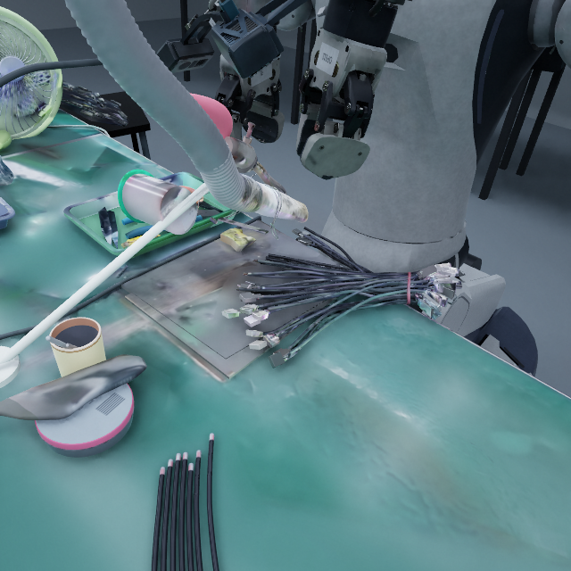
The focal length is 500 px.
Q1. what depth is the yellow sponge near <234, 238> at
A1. Around 71.1 cm.

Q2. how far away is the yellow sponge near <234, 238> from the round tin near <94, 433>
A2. Around 35.1 cm.

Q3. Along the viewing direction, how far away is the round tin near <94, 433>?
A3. Around 43.4 cm.

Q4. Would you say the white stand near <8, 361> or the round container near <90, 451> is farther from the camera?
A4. The white stand.

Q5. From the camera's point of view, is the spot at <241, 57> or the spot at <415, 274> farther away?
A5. The spot at <415, 274>.

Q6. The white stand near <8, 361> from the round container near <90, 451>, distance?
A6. Around 15.1 cm.

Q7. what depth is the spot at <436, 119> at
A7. Around 64.6 cm.

